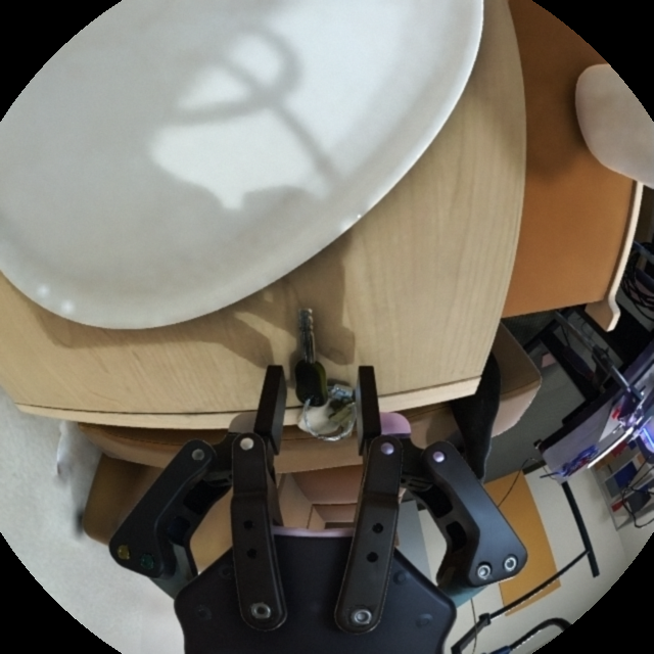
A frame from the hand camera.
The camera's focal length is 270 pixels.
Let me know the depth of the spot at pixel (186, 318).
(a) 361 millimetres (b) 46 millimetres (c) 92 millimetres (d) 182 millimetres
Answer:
c
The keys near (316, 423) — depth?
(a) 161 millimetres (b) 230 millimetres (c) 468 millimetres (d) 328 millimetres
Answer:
a
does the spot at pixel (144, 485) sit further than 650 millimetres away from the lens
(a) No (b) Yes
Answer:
a
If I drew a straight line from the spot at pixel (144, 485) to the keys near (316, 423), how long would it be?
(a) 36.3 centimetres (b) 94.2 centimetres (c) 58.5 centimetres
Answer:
a
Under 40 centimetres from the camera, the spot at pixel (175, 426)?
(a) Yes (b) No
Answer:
a
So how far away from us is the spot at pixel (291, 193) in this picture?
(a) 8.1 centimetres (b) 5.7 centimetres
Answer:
a
